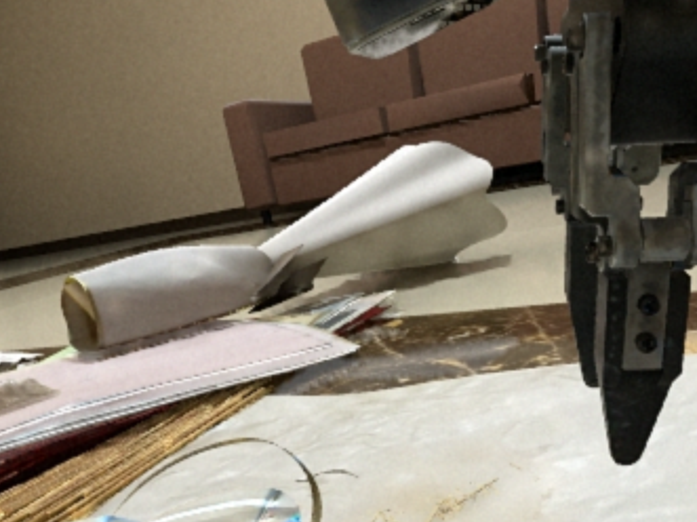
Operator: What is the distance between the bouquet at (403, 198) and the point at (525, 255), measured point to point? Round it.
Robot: about 8 in
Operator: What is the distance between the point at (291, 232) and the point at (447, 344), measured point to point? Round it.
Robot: about 14 in
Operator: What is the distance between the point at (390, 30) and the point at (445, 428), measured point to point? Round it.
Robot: about 11 in
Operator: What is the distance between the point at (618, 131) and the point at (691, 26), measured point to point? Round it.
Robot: about 1 in
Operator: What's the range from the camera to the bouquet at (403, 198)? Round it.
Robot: about 36 in
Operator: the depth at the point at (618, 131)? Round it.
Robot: about 6 in
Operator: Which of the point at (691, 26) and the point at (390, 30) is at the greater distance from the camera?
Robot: the point at (390, 30)
